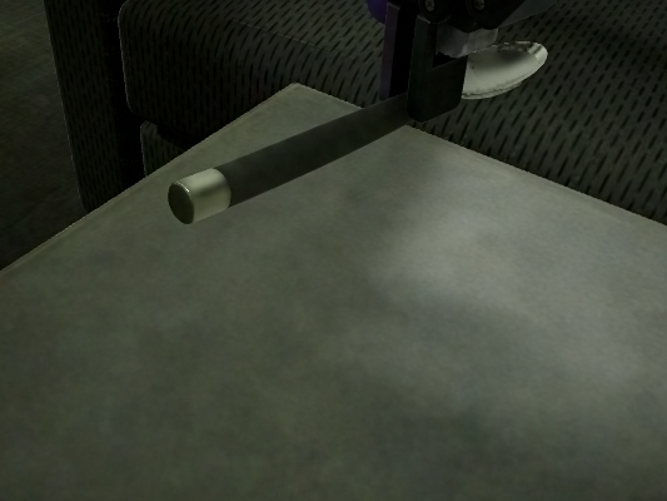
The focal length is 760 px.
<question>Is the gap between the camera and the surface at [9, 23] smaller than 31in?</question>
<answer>no</answer>
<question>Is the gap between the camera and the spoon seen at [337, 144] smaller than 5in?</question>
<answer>no</answer>
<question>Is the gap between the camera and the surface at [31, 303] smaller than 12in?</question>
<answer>no</answer>
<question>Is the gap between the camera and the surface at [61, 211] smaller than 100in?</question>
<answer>yes</answer>
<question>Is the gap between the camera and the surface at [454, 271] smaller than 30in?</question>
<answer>yes</answer>
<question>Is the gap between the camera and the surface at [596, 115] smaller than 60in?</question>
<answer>yes</answer>
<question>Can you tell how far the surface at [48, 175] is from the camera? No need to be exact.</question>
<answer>49in</answer>
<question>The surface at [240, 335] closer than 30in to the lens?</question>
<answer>yes</answer>
